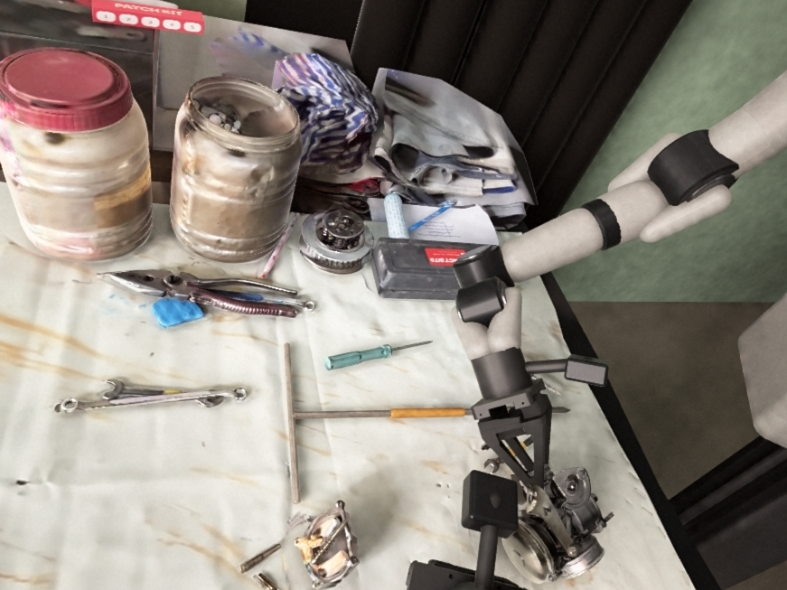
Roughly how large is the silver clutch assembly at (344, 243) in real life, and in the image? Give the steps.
Physical size ≈ 10.1 cm
Edges: (301, 231), (371, 251)
Size in pixels = √((371 − 301)² + (251 − 231)²) = 73 px
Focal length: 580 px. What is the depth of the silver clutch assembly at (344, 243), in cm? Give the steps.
Distance = focal length × physical size / size in pixels = 580 × 10.1 / 73 = 80.2 cm
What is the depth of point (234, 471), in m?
0.585
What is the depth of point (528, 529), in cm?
56.7
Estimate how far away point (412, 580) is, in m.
0.443
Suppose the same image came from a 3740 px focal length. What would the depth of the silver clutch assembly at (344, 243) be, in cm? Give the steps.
Distance = focal length × physical size / size in pixels = 3740 × 10.1 / 73 = 517.5 cm
